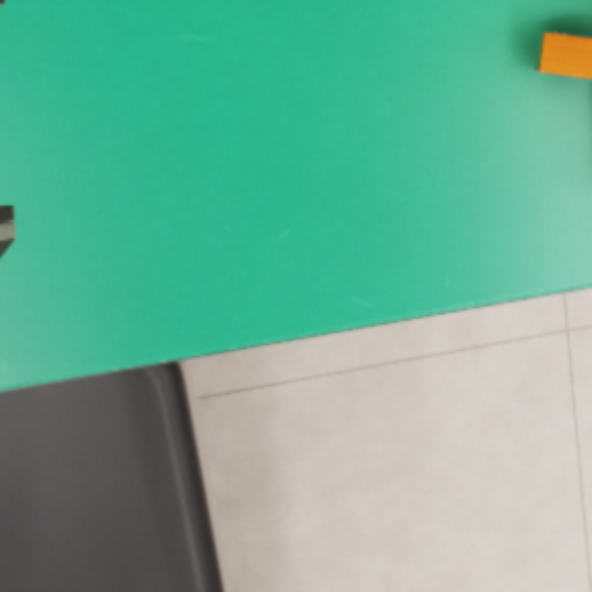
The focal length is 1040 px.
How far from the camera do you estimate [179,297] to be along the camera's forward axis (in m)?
0.32

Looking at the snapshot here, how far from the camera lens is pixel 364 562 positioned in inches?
49.81

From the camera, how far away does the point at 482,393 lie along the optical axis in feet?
4.03

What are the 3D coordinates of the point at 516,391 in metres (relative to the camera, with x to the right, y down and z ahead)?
(0.265, 0.114, 1.231)

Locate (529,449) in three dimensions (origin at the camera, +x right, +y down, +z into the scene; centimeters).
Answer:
(28.4, 18.6, 125.1)

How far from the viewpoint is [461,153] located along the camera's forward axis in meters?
0.32

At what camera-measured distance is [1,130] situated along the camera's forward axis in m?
0.31

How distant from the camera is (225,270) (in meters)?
0.32

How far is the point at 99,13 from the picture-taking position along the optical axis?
0.987ft

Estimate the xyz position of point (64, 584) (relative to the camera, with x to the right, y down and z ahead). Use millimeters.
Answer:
(-201, 254, 958)

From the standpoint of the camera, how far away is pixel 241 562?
1.25m

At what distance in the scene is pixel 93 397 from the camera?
917 mm
